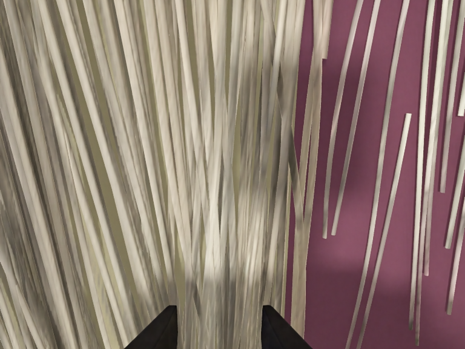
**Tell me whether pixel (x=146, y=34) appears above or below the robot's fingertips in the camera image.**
Above.

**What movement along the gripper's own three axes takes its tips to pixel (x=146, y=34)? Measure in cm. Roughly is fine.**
Left by 2 cm, up by 9 cm, forward by 1 cm.

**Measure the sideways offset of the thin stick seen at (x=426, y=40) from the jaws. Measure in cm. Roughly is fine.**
Right by 6 cm.

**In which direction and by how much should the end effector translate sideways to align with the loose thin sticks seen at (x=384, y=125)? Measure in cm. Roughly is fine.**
Right by 5 cm.

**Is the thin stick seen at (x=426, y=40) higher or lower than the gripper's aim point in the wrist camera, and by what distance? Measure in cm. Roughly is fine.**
Up by 9 cm.

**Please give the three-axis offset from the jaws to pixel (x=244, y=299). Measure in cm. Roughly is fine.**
Right by 1 cm, up by 0 cm, forward by 1 cm.

